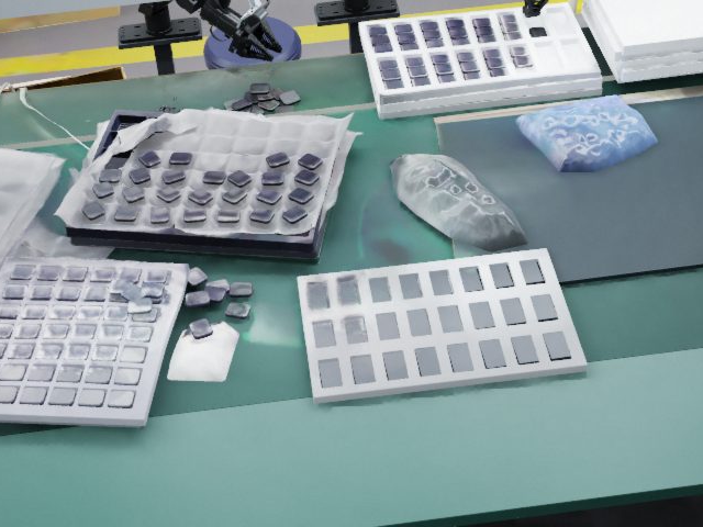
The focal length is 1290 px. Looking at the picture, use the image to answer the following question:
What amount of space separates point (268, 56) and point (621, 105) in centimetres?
82.2

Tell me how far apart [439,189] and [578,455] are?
2.245 feet

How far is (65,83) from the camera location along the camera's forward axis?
12.725ft

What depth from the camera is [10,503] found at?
7.178 feet

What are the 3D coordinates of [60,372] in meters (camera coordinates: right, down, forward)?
(-0.533, 0.201, 2.355)

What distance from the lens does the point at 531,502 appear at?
2144mm

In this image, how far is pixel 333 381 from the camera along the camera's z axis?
2.338 m

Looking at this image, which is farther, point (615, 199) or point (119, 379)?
point (615, 199)

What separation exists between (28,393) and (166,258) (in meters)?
0.444

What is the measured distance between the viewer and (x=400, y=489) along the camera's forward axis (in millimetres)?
2175

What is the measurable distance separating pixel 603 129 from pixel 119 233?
1.061m

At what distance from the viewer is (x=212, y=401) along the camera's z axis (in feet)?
7.670

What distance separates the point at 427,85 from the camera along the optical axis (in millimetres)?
2924

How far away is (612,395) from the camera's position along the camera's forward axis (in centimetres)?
230.6

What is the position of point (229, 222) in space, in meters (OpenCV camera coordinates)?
(-0.248, -0.084, 2.610)

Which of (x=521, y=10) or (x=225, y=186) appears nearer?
(x=225, y=186)

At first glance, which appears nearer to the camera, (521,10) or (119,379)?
(119,379)
